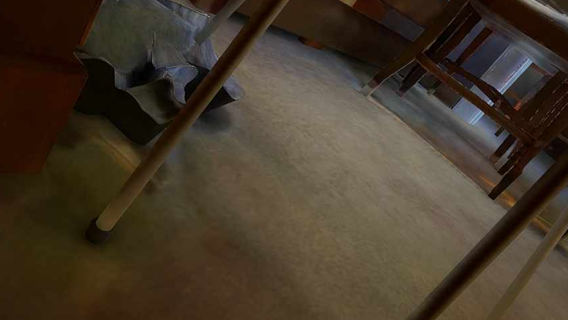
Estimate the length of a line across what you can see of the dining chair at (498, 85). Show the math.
Physical size ≈ 46.5 cm
Edge pixels: (430, 24), (555, 137)
Size in the image = √((555 − 430)² + (137 − 24)²) = 169 px
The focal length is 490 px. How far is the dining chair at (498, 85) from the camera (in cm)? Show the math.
Depth = focal length × physical size / size in the image = 490 × 46.5 / 169 = 134.8 cm
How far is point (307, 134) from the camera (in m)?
0.986
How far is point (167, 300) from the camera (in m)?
0.435
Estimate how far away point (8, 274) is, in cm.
36.8
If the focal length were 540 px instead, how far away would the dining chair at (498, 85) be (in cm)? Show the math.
Depth = focal length × physical size / size in the image = 540 × 46.5 / 169 = 148.6 cm
